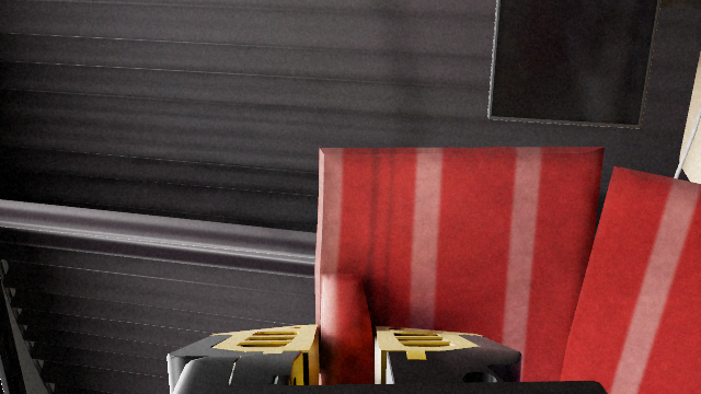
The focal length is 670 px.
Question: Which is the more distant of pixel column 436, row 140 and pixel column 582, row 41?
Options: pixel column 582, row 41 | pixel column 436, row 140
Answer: pixel column 436, row 140

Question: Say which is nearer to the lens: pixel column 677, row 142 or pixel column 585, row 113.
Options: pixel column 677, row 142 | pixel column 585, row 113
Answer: pixel column 585, row 113

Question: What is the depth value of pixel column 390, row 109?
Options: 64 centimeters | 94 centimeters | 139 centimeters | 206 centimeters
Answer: 206 centimeters

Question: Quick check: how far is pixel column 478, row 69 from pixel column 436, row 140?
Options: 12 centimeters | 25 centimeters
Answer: 25 centimeters

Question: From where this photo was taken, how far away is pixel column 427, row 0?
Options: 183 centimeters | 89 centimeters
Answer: 183 centimeters

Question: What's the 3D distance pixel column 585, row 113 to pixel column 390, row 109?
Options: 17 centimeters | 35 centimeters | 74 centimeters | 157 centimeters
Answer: 74 centimeters

